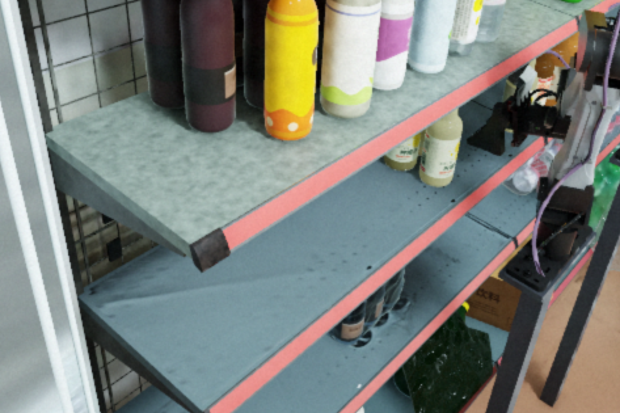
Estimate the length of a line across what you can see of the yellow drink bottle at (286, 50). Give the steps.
Physical size ≈ 6.0 cm
Edge pixels: (264, 50), (316, 50)
Size in the image = 316 - 264 = 52 px
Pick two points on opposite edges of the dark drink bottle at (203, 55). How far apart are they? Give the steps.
Physical size ≈ 5.9 cm
Edge pixels: (182, 56), (234, 54)
Size in the image = sqrt((234 - 182)^2 + (56 - 54)^2) = 52 px
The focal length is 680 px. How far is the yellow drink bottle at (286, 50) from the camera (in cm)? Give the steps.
Distance from the camera = focal length * physical size / size in the image = 680 * 6.0 / 52 = 78.5 cm
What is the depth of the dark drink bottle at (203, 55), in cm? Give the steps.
Distance from the camera = focal length * physical size / size in the image = 680 * 5.9 / 52 = 77.2 cm
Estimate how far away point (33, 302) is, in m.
0.48
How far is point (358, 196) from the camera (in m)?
1.21
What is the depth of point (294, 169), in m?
0.80
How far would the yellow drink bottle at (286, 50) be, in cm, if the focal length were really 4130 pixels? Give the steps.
Distance from the camera = focal length * physical size / size in the image = 4130 * 6.0 / 52 = 476.5 cm
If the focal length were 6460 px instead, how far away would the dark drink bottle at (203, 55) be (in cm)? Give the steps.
Distance from the camera = focal length * physical size / size in the image = 6460 * 5.9 / 52 = 733.0 cm
